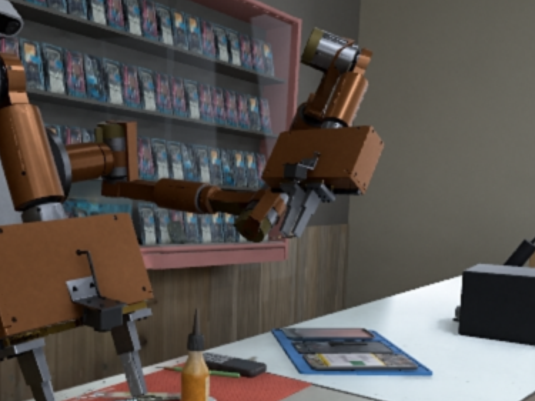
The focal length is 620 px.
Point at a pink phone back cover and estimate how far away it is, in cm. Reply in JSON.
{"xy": [307, 334], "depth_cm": 114.1}
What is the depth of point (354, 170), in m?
0.814
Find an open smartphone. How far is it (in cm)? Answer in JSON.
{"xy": [401, 364], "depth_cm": 92.6}
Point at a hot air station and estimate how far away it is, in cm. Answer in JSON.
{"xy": [530, 308], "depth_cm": 109.5}
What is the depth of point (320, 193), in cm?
85.6
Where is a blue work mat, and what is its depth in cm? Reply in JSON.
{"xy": [297, 363], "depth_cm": 95.4}
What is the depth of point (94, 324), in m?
0.485
